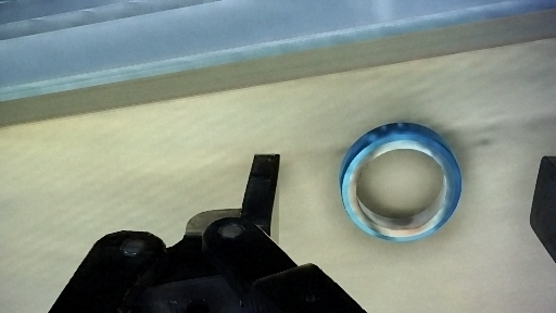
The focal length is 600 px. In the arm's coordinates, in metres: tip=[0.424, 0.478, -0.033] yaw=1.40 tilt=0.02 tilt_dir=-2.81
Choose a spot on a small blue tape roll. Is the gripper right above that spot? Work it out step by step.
Small blue tape roll: at (441, 212)
Spot straight below the gripper: (394, 151)
Offset right in the image ~ 0.014 m
Offset up in the image ~ -0.017 m
Image right, in the arm's axes = (cos(yaw), sin(yaw)) = (cos(1.40), sin(1.40)) = (0.170, 0.985)
Image up, in the arm's axes = (-sin(yaw), cos(yaw)) = (-0.985, 0.170)
Move = offset right * image right + offset up * image up = 0.014 * (0.170, 0.985) + (-0.017) * (-0.985, 0.170) = (0.019, 0.011) m
Goal = tip + move = (0.424, 0.478) + (0.019, 0.011) = (0.443, 0.489) m
Length of the move = sqrt(0.019**2 + 0.011**2) = 0.022 m
Lined up (within 0.02 m)? 0.022 >= 0.02, so no
